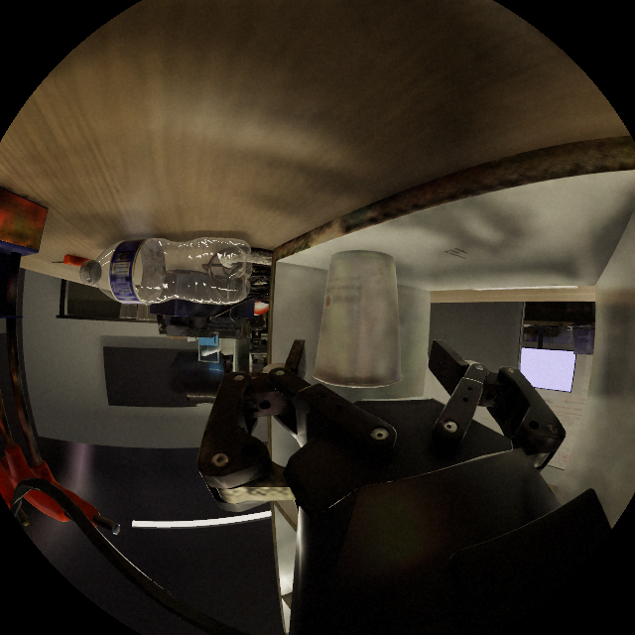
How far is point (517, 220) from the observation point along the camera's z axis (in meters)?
0.097

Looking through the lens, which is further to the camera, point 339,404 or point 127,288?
point 127,288

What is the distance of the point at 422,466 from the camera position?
0.208 ft

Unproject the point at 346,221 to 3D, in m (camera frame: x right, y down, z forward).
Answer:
(0.020, -0.065, 0.160)

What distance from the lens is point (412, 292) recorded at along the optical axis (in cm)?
38.4

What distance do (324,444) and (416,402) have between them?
4.3 centimetres

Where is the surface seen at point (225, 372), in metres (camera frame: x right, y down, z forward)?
(-0.244, 0.146, 0.623)

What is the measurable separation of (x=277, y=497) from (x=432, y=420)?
0.063 m

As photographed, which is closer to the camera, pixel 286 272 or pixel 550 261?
pixel 550 261

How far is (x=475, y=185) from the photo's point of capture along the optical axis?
0.084m

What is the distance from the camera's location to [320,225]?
18.6 centimetres

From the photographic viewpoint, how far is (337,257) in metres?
0.206

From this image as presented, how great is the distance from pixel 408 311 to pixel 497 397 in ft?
0.921

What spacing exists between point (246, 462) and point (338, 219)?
0.157 meters

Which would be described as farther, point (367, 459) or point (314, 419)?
point (314, 419)

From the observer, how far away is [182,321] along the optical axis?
428 millimetres

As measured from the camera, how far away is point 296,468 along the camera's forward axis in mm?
66
